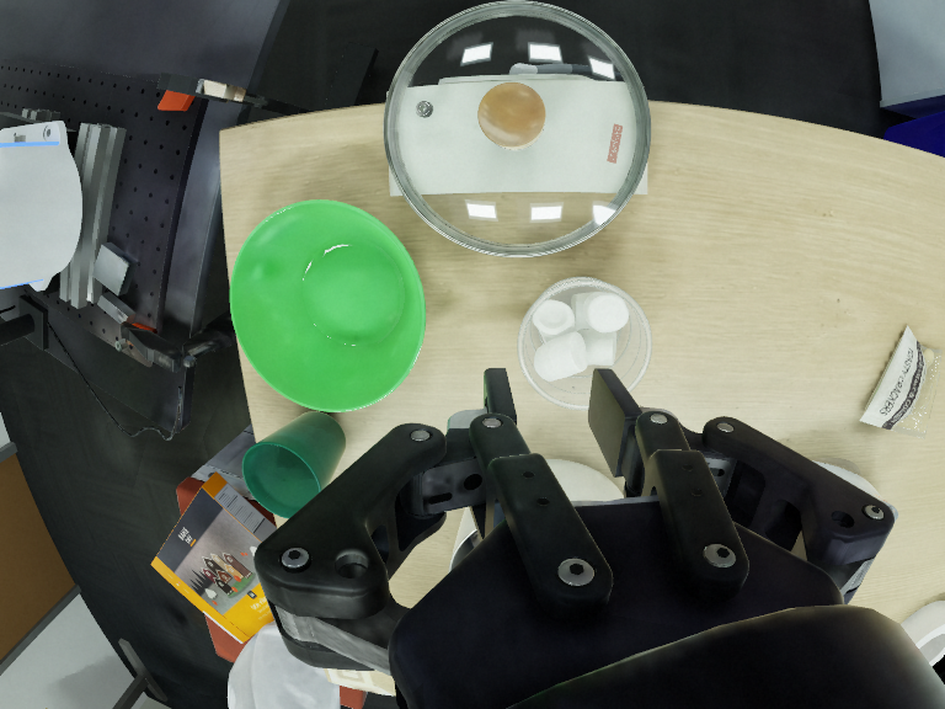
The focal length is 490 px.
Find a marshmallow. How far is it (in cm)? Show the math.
Pixel: (609, 318)
Opposite edges: (583, 312), (628, 312)
Size in the image = 628 - 583 = 45 px
True size: about 3.1 cm
Depth = focal length * true size / size in the image = 490 * 3.1 / 45 = 33.8 cm
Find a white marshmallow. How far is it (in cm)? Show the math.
Pixel: (556, 358)
Opposite edges: (534, 366), (585, 349)
Size in the image = sqrt((585 - 534)^2 + (366 - 349)^2) = 54 px
True size: about 3.9 cm
Depth = focal length * true size / size in the image = 490 * 3.9 / 54 = 35.4 cm
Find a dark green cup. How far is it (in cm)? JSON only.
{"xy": [273, 474], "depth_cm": 41.0}
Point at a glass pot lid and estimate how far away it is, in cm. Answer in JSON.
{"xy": [526, 152], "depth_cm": 26.7}
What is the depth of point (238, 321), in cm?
35.0
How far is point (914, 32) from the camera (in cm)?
59.8
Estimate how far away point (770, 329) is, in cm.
35.7
